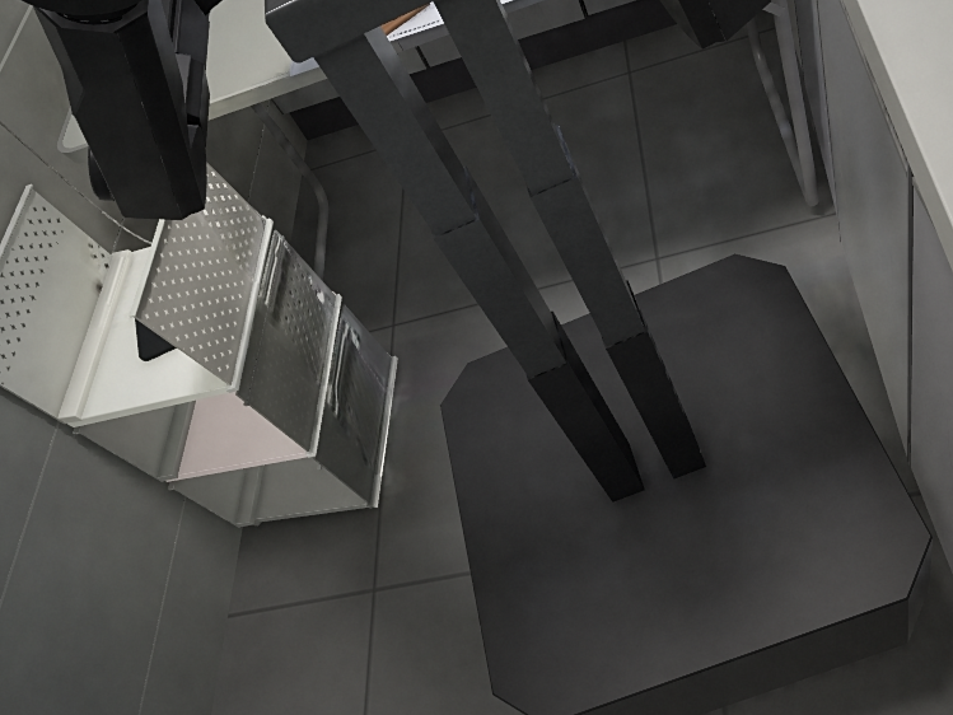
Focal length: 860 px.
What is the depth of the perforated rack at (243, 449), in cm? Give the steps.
True span ~ 72.6 cm
Edge pixels: (10, 222), (386, 441)
Span in the image = sqrt((386 - 10)**2 + (441 - 222)**2) = 435 px
Depth = focal length * true span / span in the image = 860 * 72.6 / 435 = 143.5 cm
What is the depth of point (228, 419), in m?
1.556
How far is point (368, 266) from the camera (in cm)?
203.2
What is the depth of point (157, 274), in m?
1.185
